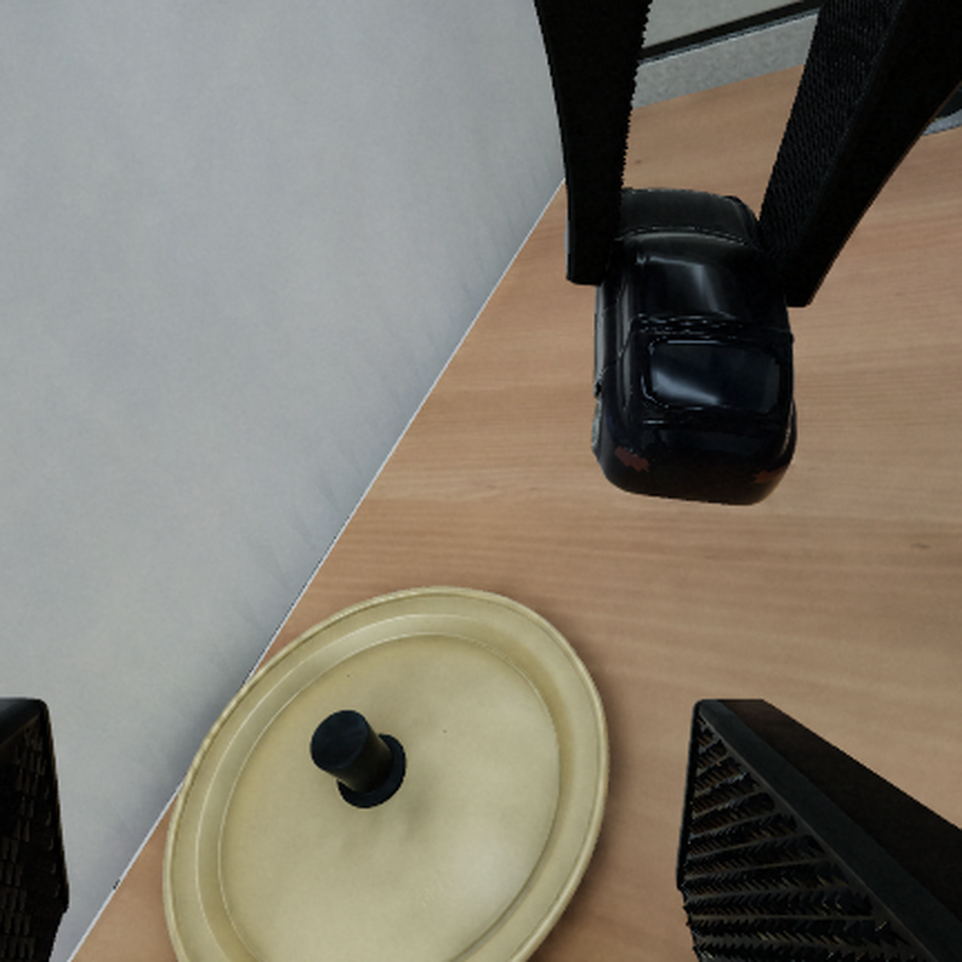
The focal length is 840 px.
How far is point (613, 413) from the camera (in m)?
0.12
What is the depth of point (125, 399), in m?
0.32
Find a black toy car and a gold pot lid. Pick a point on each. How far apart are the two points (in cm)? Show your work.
Black toy car: pixel (662, 335), depth ~ 11.6 cm
Gold pot lid: pixel (395, 789), depth ~ 28.4 cm
Difference across the image ~ 13.1 cm
Depth difference = 28.4 - 11.6 = 16.8 cm
Distance = sqrt(difference across the image**2 + depth difference**2) = sqrt(13.1**2 + 16.8**2) = 21.3 cm
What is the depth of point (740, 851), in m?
0.06
